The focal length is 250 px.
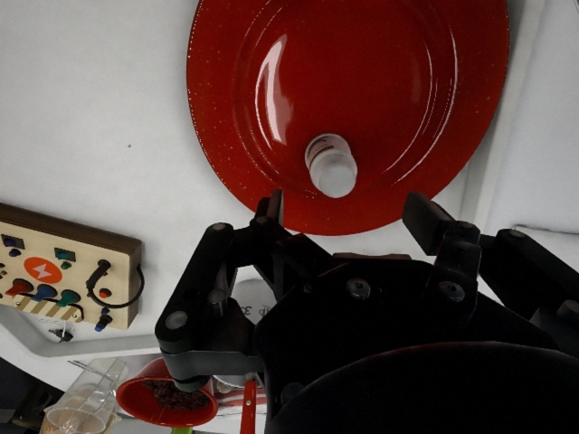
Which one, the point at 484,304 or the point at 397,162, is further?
the point at 397,162

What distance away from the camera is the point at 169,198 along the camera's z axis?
0.284 metres

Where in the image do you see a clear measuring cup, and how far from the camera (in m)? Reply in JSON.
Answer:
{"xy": [92, 393], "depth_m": 0.361}

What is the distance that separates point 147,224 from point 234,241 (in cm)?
23.9

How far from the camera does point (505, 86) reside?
0.203m

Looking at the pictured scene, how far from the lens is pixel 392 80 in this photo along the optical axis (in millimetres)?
220

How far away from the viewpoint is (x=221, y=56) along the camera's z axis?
203 millimetres

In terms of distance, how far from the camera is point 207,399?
17.93 inches

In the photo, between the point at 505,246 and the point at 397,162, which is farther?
the point at 397,162

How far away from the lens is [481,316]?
75 mm

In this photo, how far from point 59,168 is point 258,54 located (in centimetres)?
24.0

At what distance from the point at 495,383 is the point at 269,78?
0.241 metres

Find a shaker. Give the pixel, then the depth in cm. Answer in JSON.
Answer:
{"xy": [338, 166], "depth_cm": 18.8}

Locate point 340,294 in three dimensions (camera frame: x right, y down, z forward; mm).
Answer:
(14, 21, 70)

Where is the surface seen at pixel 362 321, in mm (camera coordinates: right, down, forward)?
(19, 28, 68)

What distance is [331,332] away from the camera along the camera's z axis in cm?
6.9

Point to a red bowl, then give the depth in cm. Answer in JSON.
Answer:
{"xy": [131, 397], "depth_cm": 43.0}

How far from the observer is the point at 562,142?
0.251m

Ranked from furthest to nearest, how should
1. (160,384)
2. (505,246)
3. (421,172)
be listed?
(160,384)
(421,172)
(505,246)

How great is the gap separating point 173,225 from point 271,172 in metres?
0.139
